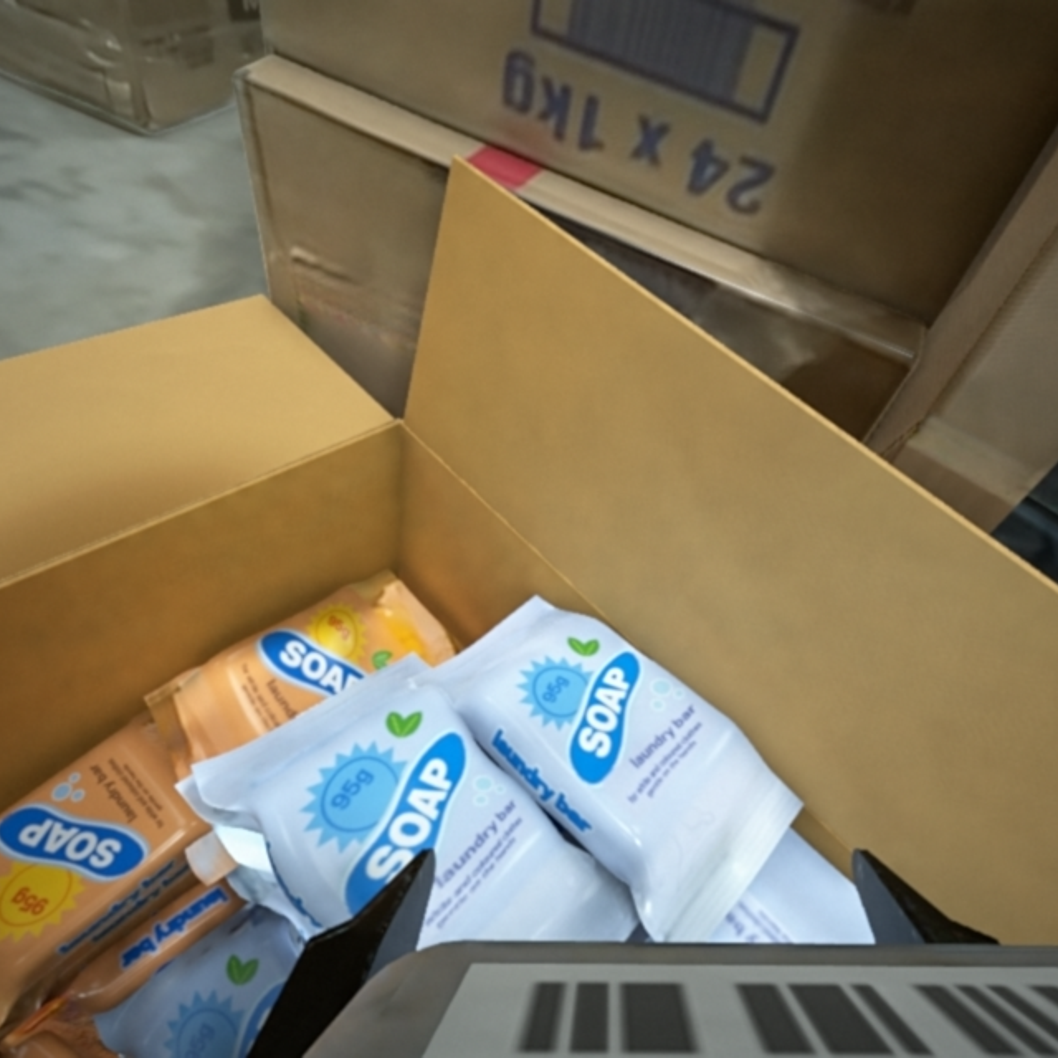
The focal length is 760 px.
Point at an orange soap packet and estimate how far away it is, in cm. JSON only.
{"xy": [22, 870], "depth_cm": 32.2}
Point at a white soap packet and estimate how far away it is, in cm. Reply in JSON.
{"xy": [670, 820], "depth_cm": 25.7}
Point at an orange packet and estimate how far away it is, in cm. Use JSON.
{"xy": [187, 918], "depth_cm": 36.0}
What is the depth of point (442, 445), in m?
0.35
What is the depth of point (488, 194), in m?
0.28
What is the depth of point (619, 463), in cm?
28.3
